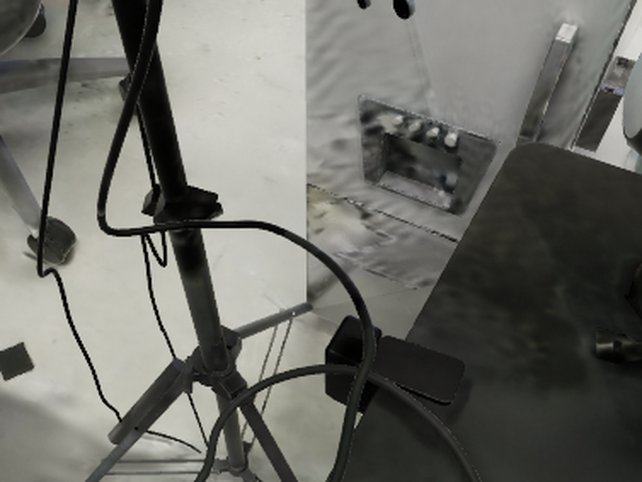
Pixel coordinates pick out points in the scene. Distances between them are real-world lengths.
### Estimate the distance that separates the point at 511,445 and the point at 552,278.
Going straight from the point at 511,445 to the point at 552,278 covers 4.2 in.

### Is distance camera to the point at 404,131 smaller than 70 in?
yes

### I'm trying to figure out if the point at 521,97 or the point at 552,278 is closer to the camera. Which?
For the point at 521,97 versus the point at 552,278, closer to the camera is the point at 552,278.

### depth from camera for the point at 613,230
In this image, the depth of the point at 613,230 is roughly 18.8 in.

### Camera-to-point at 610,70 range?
The distance from the camera to the point at 610,70 is 28.5 in.

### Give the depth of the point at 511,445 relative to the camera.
The distance between the lens and the point at 511,445 is 15.8 in.

